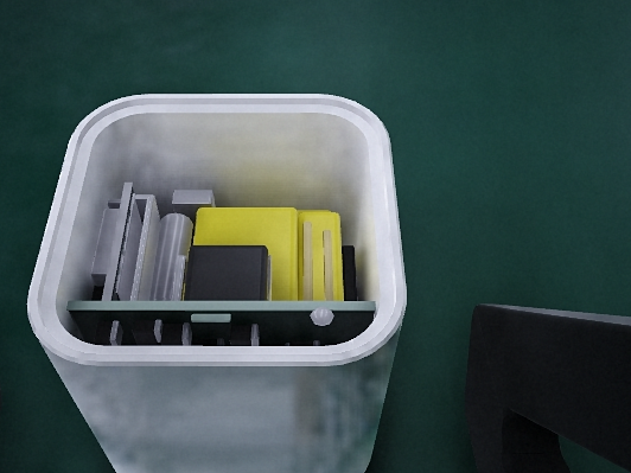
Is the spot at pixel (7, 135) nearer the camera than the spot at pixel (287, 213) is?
no
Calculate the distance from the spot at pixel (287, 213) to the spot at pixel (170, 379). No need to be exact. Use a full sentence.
In the real scene, the spot at pixel (287, 213) and the spot at pixel (170, 379) are separated by 3 centimetres, point to point.
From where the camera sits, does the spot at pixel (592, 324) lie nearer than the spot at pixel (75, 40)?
yes
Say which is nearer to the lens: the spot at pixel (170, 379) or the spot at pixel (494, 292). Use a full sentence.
The spot at pixel (170, 379) and the spot at pixel (494, 292) differ in depth, and the closer of them is the spot at pixel (170, 379).
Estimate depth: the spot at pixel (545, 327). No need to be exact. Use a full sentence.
Measured from the camera, the spot at pixel (545, 327) is 6 centimetres away.
